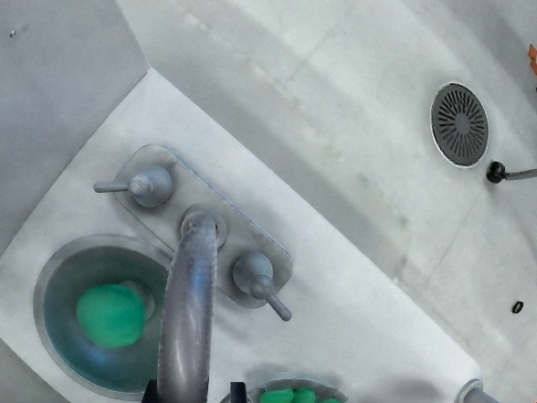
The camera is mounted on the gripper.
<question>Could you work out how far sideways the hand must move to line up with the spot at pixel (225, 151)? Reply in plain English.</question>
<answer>For the fingers to line up with the spot at pixel (225, 151), the hand should shift 1.4 centimeters to the right.</answer>
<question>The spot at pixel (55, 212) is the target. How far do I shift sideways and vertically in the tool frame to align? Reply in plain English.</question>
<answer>To center the spot at pixel (55, 212) on the tool axis, the gripper moves 13.2 centimeters to the left and 6.0 centimeters up.</answer>
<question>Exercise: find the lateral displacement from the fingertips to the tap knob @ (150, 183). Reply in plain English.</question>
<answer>Lining my fingers up with the tap knob @ (150, 183) takes a sideways move of 3.2 centimeters to the left.</answer>
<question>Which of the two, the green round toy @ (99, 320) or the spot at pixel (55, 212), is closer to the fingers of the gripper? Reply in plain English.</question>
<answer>Between the green round toy @ (99, 320) and the spot at pixel (55, 212), the closer to the fingers is the green round toy @ (99, 320).</answer>
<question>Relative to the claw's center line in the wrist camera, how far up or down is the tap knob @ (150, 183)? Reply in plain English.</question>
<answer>The vertical component of the tap knob @ (150, 183)'s offset from the gripper axis, in the wrist image, is 9.1 centimeters up.</answer>
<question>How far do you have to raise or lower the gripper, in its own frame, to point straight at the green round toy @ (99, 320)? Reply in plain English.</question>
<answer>The up/down move of the end effector in its own frame that lines it up with the green round toy @ (99, 320) is 3.7 centimeters down.</answer>
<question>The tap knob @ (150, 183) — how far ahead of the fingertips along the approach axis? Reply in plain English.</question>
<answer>The forward offset of the tap knob @ (150, 183) from the gripper's fingertips along the approach axis is 7.8 centimeters.</answer>
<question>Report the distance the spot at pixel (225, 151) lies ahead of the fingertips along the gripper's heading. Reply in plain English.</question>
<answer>Counting only the direction the gripper points, the spot at pixel (225, 151) is ahead of the jaw tips by 14.7 centimeters.</answer>
